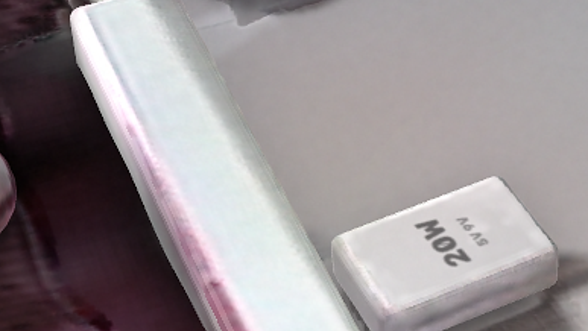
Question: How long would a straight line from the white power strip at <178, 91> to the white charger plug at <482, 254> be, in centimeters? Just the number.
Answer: 11.1

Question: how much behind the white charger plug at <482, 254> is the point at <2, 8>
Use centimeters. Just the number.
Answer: 10.5

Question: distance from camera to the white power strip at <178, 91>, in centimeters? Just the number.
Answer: 58.4

